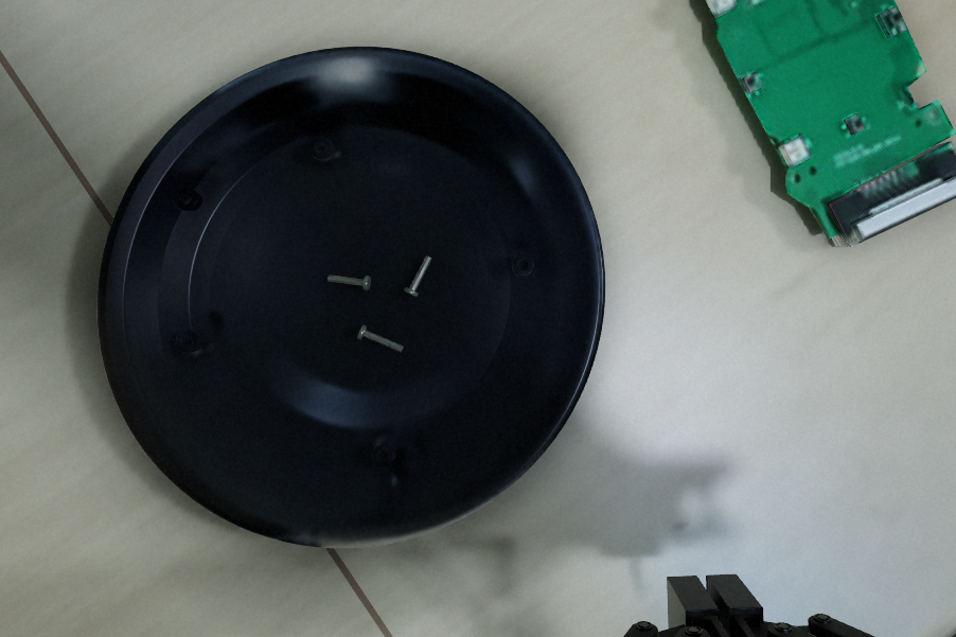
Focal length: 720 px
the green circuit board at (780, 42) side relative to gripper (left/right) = right
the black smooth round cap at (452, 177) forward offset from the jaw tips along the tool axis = 4.0 centimetres
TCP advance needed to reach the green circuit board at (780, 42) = 3.4 centimetres
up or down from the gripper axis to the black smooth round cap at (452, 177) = up
